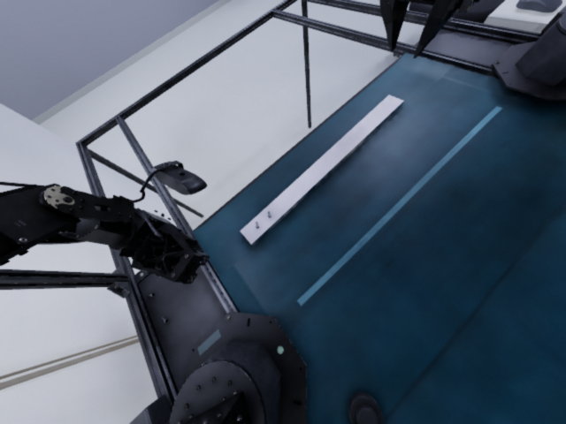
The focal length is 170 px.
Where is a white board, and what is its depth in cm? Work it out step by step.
Location: (329, 166)
Edges: (246, 238), (398, 98)
Span in the image = √((398 − 246)² + (238 − 98)²) = 207 px
Physical span ≈ 53.6 cm
Distance = focal length × physical span / span in the image = 170 × 53.6 / 207 = 44.0 cm
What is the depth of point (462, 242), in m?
0.309
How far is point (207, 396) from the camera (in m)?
0.208
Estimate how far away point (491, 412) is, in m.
0.229
